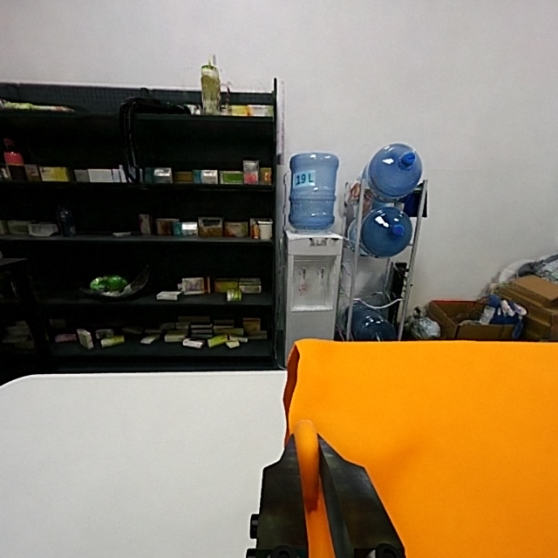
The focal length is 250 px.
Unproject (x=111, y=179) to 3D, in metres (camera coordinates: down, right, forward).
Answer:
(-0.555, -0.933, 1.370)

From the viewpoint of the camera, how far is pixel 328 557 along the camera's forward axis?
87 mm

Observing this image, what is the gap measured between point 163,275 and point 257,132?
3.841 ft

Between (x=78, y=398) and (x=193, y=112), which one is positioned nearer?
(x=78, y=398)

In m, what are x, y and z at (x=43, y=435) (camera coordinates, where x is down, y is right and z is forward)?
(0.186, -0.280, 0.293)

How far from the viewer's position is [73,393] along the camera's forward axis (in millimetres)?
355

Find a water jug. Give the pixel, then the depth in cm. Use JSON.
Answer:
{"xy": [381, 230], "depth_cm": 131.8}

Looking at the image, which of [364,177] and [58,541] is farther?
[364,177]

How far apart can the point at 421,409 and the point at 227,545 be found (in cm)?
20.2

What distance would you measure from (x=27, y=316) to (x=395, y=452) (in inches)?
75.97

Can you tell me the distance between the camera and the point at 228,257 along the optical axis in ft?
5.881

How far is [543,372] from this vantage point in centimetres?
15.5

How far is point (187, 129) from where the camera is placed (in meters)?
1.342

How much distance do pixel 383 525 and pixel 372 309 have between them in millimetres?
1757

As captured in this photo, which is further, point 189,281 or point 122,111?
point 189,281

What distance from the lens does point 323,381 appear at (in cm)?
14.9

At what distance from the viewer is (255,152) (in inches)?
62.25

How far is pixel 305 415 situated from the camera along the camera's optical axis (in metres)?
0.132

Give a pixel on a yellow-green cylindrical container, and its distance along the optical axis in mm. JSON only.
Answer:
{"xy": [214, 103], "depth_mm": 1190}
